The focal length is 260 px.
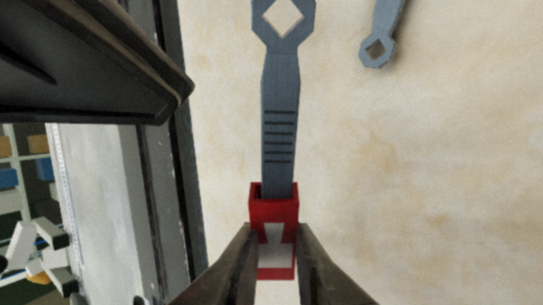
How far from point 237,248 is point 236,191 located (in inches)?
5.37

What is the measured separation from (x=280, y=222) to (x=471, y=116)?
0.324 feet

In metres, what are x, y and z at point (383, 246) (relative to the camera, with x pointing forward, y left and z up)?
(0.150, -0.066, -0.055)

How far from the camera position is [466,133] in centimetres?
11.7

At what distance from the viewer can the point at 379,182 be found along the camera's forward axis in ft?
0.479

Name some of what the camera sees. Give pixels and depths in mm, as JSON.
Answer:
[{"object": "red rectangular holder", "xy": [281, 247], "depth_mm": 119}]

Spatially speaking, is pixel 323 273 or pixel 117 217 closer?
pixel 323 273

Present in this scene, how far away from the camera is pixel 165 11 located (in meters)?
0.261

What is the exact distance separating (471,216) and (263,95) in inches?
4.55

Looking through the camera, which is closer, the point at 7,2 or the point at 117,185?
the point at 7,2

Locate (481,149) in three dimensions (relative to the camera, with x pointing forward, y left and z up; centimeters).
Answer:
(11.4, -9.5, 0.1)

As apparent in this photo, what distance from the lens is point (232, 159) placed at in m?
0.225

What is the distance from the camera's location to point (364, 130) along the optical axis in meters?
0.147

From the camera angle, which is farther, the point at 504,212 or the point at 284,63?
the point at 504,212

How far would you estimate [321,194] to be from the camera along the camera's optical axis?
172mm

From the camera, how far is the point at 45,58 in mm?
78

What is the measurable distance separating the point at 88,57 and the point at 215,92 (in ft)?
0.493

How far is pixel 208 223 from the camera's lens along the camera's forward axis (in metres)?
0.264
